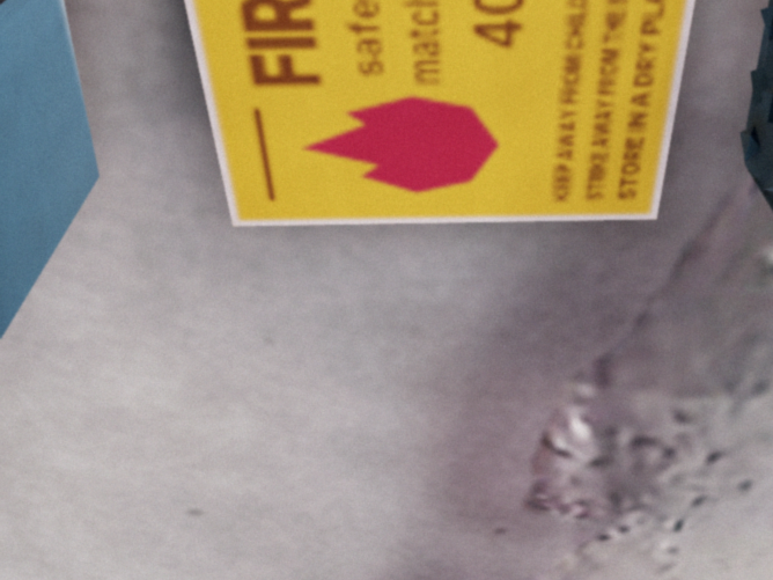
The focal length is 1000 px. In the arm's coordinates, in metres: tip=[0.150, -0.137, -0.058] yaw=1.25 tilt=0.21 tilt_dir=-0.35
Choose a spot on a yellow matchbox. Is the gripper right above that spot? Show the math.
Yellow matchbox: at (341, 114)
Where the gripper would land: (415, 44)
Error right in the image ≈ -0.008 m
Error up in the image ≈ -0.008 m
Image right, in the arm's axes = (cos(yaw), sin(yaw)) = (cos(1.25), sin(1.25)) = (0.315, 0.949)
Image up, in the arm's axes = (-sin(yaw), cos(yaw)) = (-0.949, 0.315)
Move = error right * image right + error up * image up = -0.008 * (0.315, 0.949) + (-0.008) * (-0.949, 0.315) = (0.005, -0.010) m
Target = tip + move = (0.150, -0.137) + (0.005, -0.010) = (0.155, -0.147) m
Length of the move = sqrt(0.005^2 + (-0.010)^2) = 0.011 m
Lined up (within 0.02 m)? 0.011 < 0.02, so yes
